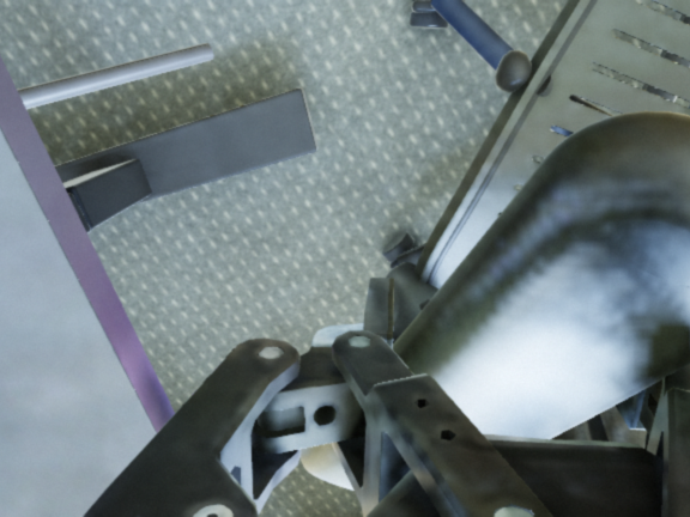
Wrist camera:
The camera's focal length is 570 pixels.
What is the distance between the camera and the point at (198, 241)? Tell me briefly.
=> Looks like 981 millimeters.
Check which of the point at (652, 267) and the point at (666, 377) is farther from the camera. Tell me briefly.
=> The point at (666, 377) is the more distant one.
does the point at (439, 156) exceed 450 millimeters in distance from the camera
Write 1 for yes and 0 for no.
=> 1
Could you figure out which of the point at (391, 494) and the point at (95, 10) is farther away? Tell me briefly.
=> The point at (95, 10) is the farther one.
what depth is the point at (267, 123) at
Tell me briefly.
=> Close to 821 millimeters.
